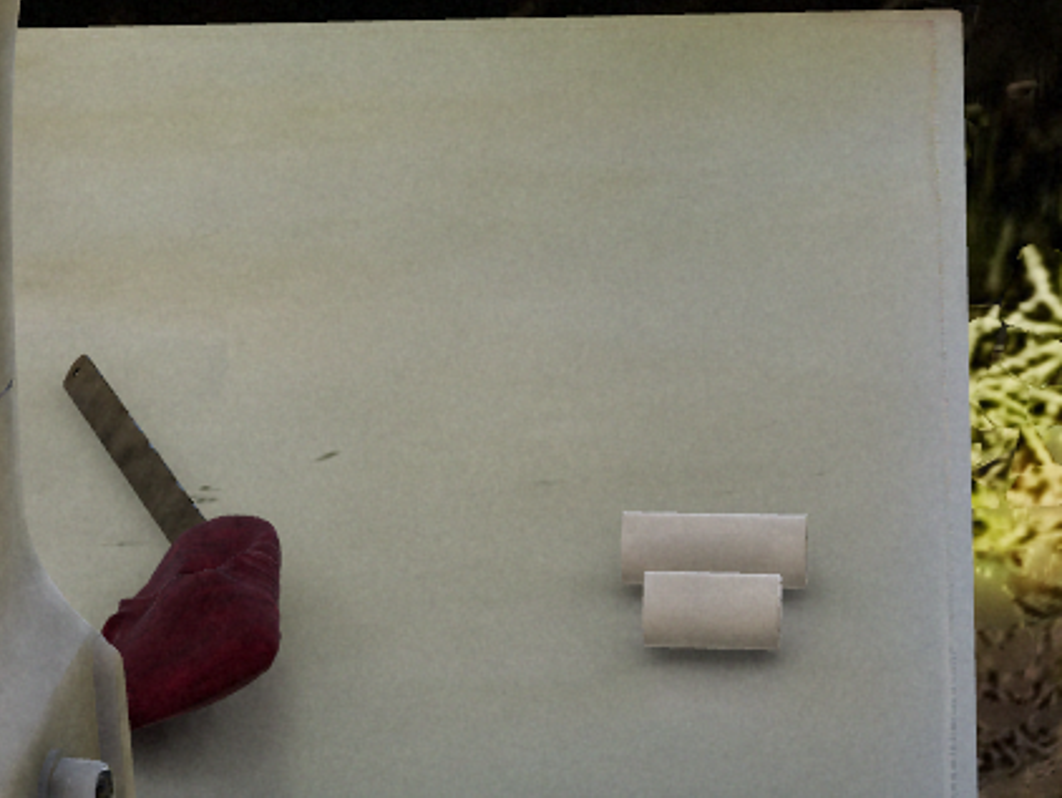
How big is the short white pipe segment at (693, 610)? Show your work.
Physical size ≈ 3.4 cm
Endpoints: (642, 610), (779, 610)
Size in the image = 779 - 642 = 137 px
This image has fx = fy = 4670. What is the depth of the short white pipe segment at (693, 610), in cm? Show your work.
Depth = focal length × physical size / size in the image = 4670 × 3.4 / 137 = 115.9 cm
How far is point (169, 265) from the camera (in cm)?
156.5
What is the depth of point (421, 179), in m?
1.662
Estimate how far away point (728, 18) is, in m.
1.893
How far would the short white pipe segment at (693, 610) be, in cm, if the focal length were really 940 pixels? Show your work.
Depth = focal length × physical size / size in the image = 940 × 3.4 / 137 = 23.3 cm
